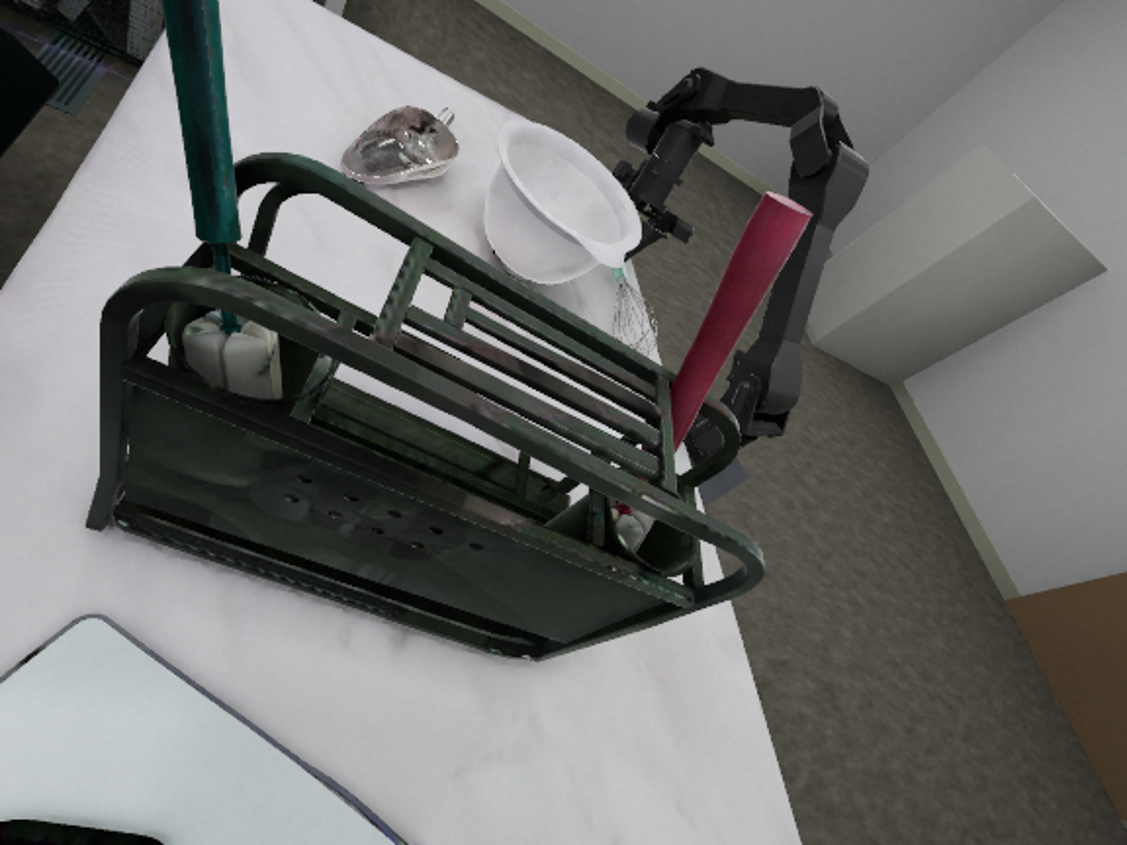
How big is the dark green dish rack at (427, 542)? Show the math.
Actual size ≈ 35.0 cm
Edge pixels: (101, 312), (696, 498)
Size in pixels = √((696 - 101)² + (498 - 312)²) = 623 px
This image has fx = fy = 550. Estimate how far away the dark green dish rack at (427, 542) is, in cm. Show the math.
Distance from the camera = focal length · actual size / size in pixels = 550 · 35.0 / 623 = 30.9 cm
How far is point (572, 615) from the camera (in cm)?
38.4
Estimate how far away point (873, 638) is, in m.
2.008
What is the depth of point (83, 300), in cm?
42.5
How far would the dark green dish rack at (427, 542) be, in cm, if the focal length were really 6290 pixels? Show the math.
Distance from the camera = focal length · actual size / size in pixels = 6290 · 35.0 / 623 = 353.4 cm
